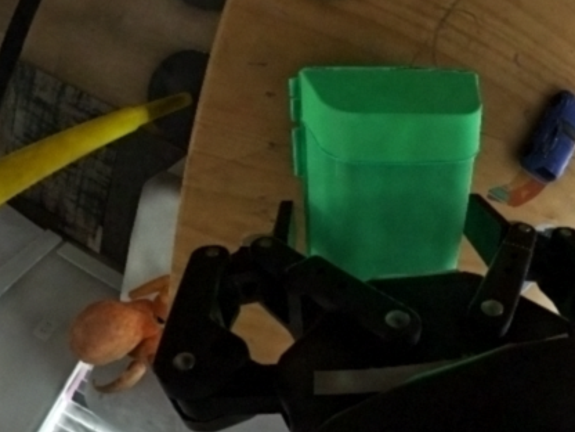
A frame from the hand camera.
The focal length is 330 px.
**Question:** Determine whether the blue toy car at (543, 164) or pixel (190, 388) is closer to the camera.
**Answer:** pixel (190, 388)

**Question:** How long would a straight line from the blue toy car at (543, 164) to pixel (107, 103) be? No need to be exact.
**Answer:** 137 centimetres

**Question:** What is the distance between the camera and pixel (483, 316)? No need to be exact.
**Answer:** 7 centimetres

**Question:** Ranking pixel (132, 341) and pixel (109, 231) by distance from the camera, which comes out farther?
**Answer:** pixel (109, 231)

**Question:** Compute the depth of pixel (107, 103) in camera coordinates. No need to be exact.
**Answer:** 113 centimetres

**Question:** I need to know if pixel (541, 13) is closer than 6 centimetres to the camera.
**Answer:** no

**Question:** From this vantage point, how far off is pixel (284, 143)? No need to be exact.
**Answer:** 21 centimetres

